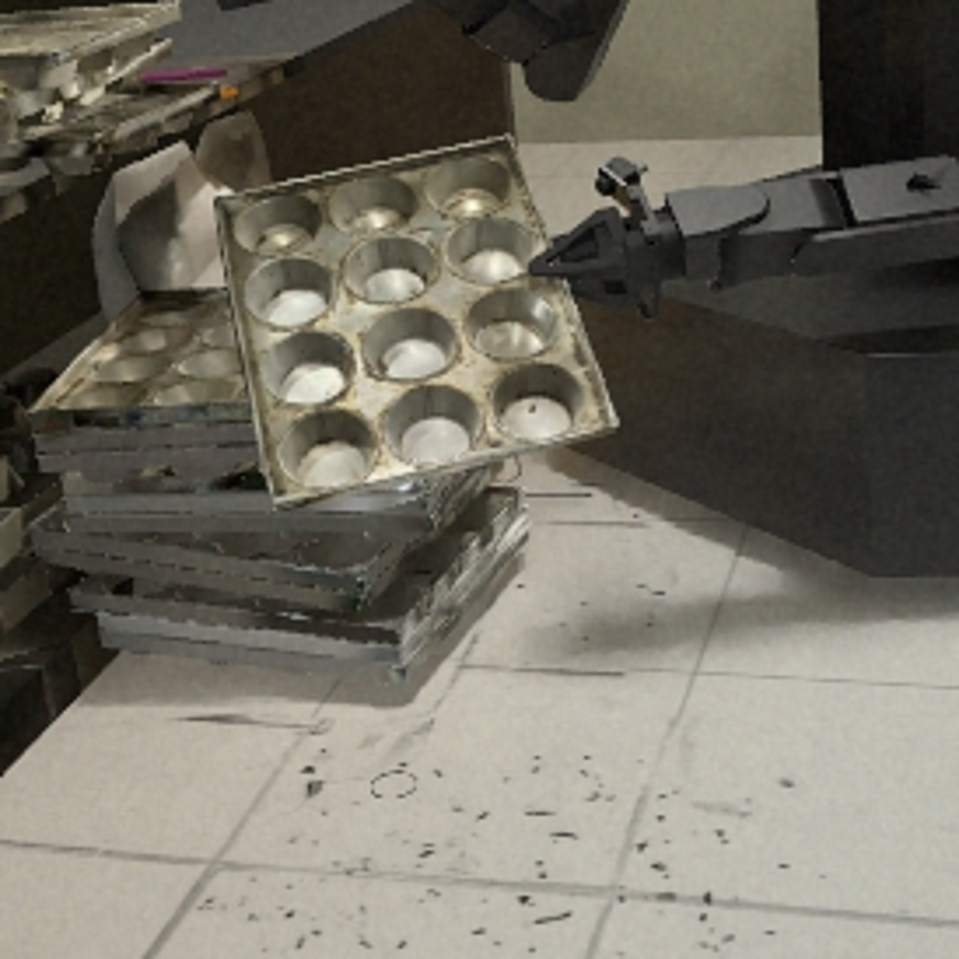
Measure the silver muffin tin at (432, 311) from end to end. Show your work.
Physical span ≈ 26.9 cm
Edges: (238, 356), (566, 281)
Apparent span = sqrt((566 - 238)^2 + (356 - 281)^2) = 336 px
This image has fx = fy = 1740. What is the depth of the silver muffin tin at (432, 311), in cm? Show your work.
Depth = focal length * physical span / apparent span = 1740 * 26.9 / 336 = 139.3 cm
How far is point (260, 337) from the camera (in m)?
1.39
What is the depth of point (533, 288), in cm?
140.7
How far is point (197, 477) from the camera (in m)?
1.46
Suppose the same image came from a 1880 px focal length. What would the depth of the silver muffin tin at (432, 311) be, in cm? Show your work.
Depth = focal length * physical span / apparent span = 1880 * 26.9 / 336 = 150.5 cm
